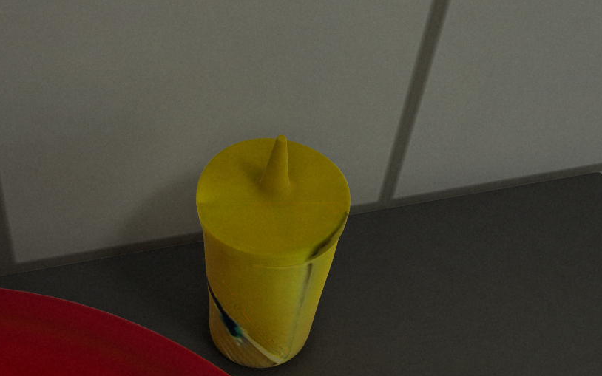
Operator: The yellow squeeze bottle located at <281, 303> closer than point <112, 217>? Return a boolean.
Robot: True
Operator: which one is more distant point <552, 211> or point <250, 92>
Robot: point <552, 211>
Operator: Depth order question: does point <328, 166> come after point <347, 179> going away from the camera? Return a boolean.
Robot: False
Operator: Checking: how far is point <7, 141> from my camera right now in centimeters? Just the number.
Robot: 47.4
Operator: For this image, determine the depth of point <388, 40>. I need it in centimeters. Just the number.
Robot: 50.5
